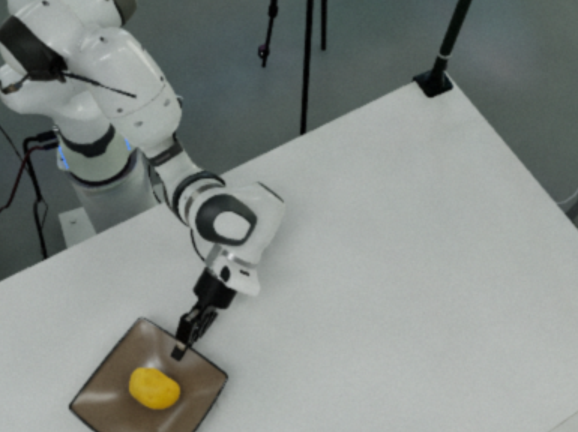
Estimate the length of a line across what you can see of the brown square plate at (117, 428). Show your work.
Actual size ≈ 21.4 cm
Opposite edges: (103, 360), (196, 429)
Size in pixels = sqrt((196 - 103)^2 + (429 - 360)^2) = 116 px
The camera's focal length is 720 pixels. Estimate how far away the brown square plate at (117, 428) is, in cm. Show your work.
Distance from the camera = focal length * actual size / size in pixels = 720 * 21.4 / 116 = 132.8 cm
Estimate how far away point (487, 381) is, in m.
1.40
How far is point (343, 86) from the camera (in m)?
2.65
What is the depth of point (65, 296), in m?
1.43
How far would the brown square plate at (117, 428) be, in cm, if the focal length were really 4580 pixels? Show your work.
Distance from the camera = focal length * actual size / size in pixels = 4580 * 21.4 / 116 = 844.9 cm
